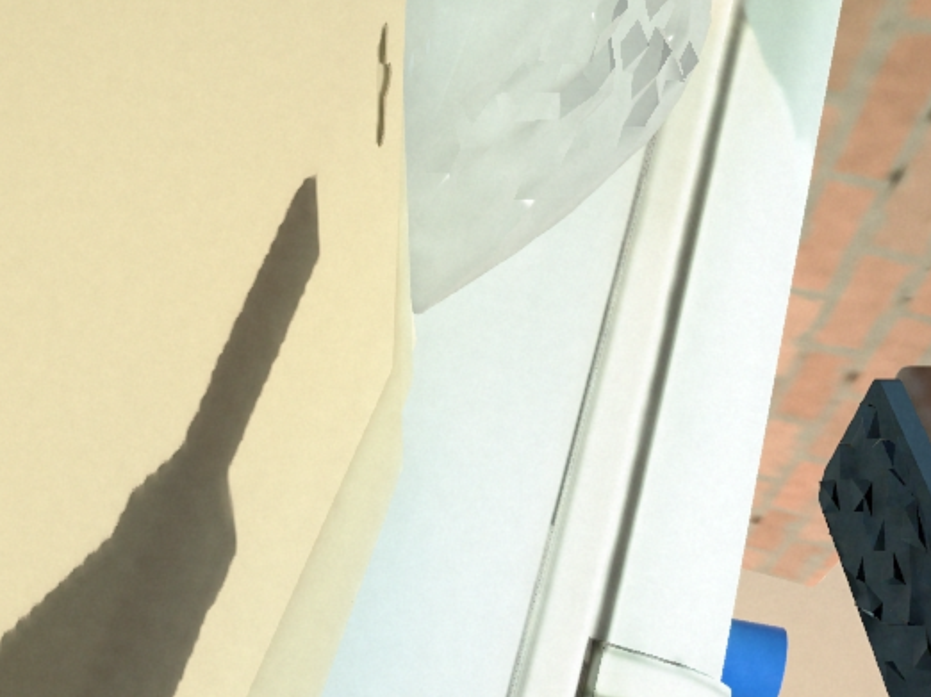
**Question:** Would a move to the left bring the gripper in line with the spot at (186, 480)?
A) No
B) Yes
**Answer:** B

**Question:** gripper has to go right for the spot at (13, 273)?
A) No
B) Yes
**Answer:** A

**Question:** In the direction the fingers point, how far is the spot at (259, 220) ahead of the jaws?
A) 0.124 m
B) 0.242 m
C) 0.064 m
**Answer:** C

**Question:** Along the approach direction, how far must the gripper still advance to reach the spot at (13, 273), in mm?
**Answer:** 11 mm

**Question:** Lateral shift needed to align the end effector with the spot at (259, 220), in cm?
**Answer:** Left 1.5 cm

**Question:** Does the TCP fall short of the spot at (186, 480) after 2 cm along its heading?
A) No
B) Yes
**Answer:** B

